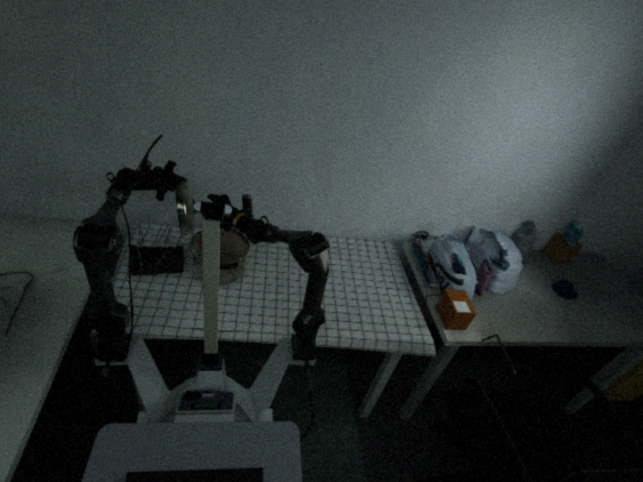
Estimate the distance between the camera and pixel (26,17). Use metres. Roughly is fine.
1.2 metres
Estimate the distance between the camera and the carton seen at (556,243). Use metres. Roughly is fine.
2.0 metres
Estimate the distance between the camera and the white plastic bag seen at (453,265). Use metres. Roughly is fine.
1.6 metres
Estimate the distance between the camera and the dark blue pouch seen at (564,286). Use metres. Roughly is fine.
1.8 metres
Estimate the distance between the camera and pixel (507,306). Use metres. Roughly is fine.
1.7 metres
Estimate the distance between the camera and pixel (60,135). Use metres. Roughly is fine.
1.4 metres
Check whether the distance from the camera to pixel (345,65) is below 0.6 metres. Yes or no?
No
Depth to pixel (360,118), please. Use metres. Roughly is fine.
1.5 metres
